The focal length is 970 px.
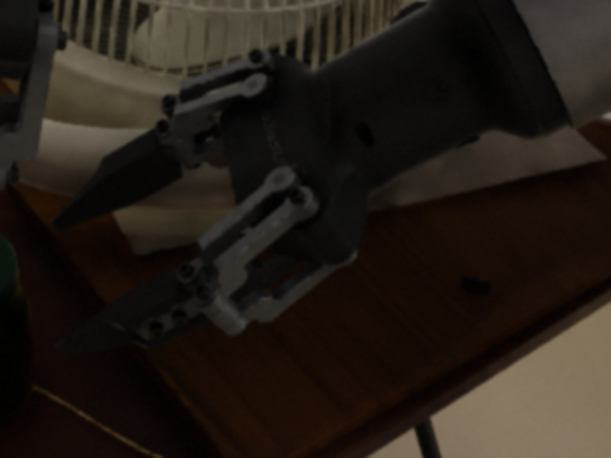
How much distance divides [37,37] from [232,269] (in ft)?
0.345

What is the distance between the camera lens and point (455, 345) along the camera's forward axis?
488 millimetres

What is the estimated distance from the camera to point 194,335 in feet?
1.505

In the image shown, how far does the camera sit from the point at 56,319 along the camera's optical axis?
0.461m

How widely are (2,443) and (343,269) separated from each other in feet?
0.638

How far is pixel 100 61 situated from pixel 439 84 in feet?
0.661

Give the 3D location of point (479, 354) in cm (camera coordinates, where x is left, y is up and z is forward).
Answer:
(-8.6, -6.3, 50.1)

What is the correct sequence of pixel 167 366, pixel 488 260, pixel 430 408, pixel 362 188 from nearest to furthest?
1. pixel 362 188
2. pixel 167 366
3. pixel 430 408
4. pixel 488 260

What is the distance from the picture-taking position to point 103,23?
607 mm

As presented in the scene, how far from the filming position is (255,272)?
34.9 centimetres

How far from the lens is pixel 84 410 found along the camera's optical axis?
42.9 centimetres

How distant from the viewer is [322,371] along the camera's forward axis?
0.459 metres

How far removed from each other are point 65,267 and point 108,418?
0.092 m

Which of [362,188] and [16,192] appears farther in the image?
[16,192]

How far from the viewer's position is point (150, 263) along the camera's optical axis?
0.485 metres

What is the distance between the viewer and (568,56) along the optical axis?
0.308m

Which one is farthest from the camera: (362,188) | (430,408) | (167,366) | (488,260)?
(488,260)

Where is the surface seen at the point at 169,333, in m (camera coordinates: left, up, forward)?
(0.049, -0.038, 0.351)

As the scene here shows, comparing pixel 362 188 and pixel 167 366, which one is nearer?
pixel 362 188

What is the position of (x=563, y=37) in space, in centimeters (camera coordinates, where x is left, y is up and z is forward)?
(-7.7, 5.8, 30.6)

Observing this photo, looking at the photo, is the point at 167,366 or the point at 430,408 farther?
the point at 430,408

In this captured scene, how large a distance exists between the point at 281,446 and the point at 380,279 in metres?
0.119

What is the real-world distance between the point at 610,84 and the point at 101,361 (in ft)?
0.836
